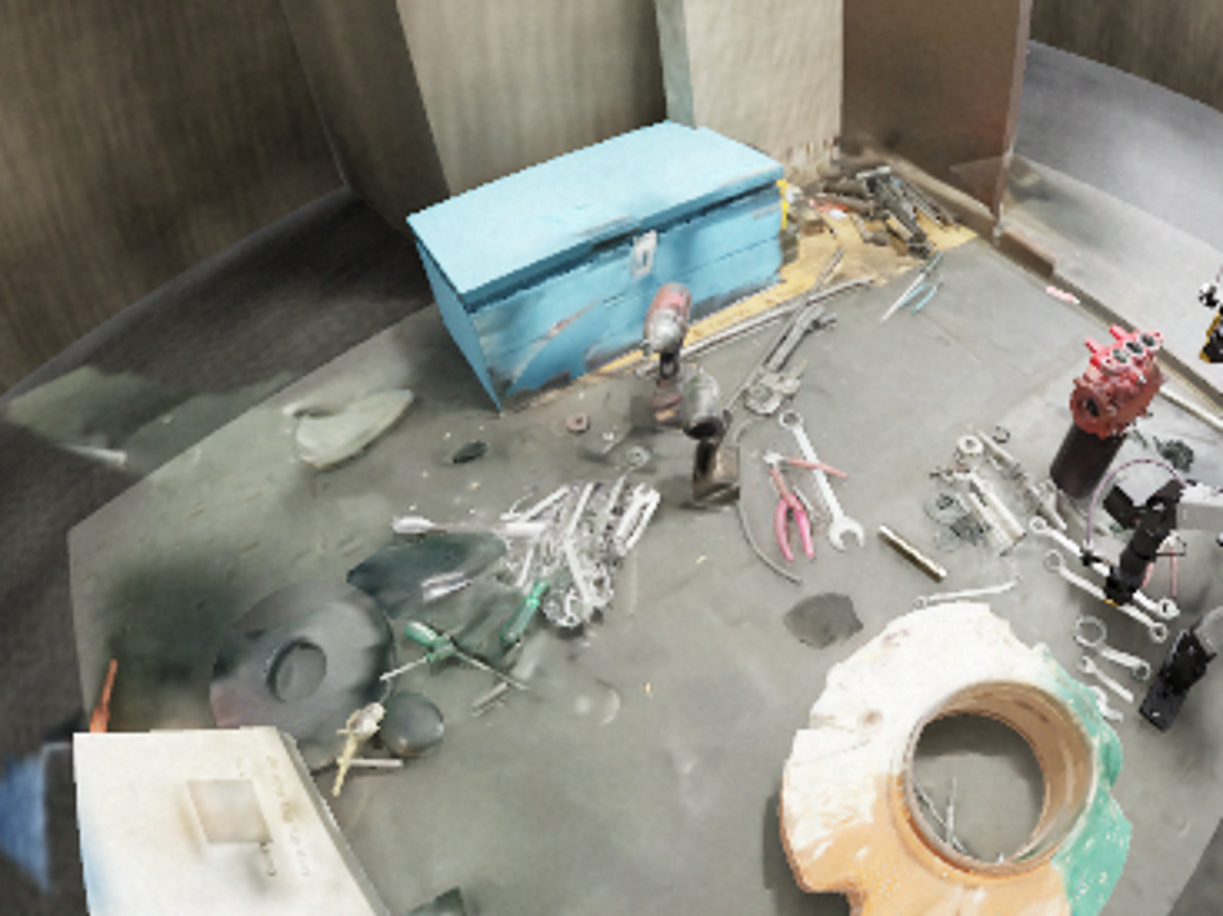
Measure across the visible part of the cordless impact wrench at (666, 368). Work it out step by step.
Real size ≈ 31.0 cm
Edge pixels: (666, 283), (666, 429)
Apparent size = 429 − 283 = 146 px
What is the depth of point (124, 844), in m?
0.775
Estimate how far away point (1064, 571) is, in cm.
103.1
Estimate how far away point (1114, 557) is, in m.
0.903
